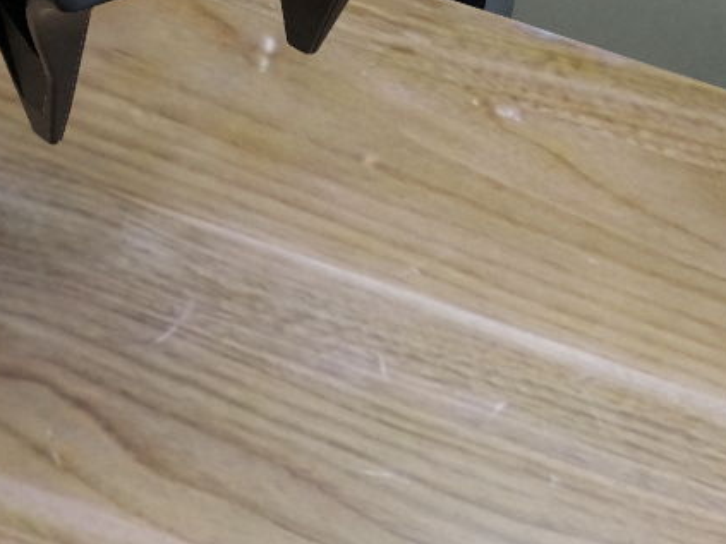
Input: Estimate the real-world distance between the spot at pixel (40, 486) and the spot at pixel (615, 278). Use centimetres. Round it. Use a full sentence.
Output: The distance from the spot at pixel (40, 486) to the spot at pixel (615, 278) is 20 centimeters.
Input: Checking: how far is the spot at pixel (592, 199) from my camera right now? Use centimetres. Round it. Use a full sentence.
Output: By my estimate, the spot at pixel (592, 199) is 86 centimeters from the camera.
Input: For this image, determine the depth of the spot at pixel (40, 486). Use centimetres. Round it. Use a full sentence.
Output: The range from the camera to the spot at pixel (40, 486) is 81 centimeters.
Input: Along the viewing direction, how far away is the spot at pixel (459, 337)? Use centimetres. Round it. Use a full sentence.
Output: The spot at pixel (459, 337) appears at a camera distance of 84 centimeters.
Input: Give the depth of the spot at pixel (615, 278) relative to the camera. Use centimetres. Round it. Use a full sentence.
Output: The spot at pixel (615, 278) lies at roughly 85 centimeters from the camera.
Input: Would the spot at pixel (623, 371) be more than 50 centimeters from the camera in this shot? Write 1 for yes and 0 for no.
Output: 1
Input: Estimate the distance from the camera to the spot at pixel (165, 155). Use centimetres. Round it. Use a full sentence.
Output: The distance from the camera to the spot at pixel (165, 155) comes out to 85 centimeters.
